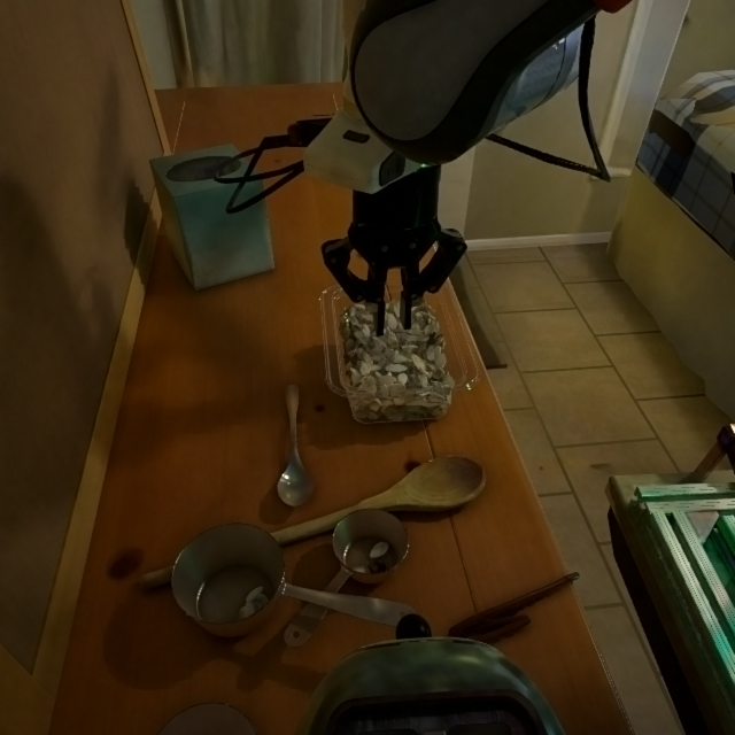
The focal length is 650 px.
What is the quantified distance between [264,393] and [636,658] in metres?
1.12

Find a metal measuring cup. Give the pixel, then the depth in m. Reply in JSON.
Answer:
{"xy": [202, 579], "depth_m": 0.515}

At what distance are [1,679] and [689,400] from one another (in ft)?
6.46

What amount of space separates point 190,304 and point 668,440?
4.957 ft

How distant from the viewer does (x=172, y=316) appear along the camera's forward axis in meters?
0.78

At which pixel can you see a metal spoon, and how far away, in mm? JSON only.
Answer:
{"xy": [300, 490], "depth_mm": 579}

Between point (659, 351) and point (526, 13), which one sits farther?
point (659, 351)

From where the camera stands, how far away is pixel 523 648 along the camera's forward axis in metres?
0.48

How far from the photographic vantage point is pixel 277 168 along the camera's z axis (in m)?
1.09

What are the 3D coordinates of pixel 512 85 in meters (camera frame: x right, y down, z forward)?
(0.079, -0.154, 0.353)

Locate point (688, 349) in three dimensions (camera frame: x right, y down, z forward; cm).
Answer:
(101.8, -5.6, 205.2)

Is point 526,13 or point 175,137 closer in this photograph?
point 526,13

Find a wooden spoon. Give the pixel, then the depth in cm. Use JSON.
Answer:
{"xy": [434, 490], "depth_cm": 58.2}

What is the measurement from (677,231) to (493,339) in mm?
675

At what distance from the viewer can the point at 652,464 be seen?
176.0 centimetres

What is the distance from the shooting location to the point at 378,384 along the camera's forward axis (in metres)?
0.63

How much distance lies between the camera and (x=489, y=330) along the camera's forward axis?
216.3cm

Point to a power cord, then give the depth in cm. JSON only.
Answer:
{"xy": [463, 627], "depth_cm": 48.2}

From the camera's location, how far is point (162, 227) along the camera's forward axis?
94.3cm

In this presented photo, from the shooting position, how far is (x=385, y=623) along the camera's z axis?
0.45 metres
